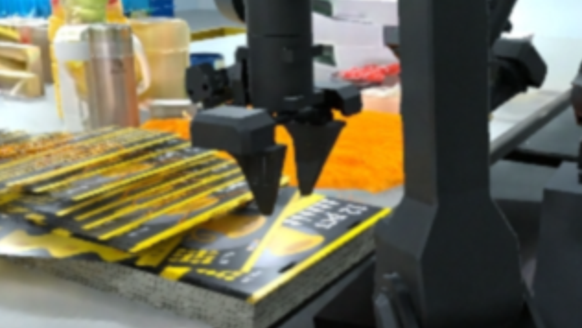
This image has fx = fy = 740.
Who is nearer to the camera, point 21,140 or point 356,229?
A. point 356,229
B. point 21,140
A.
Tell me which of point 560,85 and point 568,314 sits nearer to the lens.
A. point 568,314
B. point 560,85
A.
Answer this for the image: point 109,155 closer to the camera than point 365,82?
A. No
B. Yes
B.
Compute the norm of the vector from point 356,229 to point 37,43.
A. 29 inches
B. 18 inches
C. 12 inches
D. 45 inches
D.
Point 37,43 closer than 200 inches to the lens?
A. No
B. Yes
B.
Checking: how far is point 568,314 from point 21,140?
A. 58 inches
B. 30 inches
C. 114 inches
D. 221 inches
B.
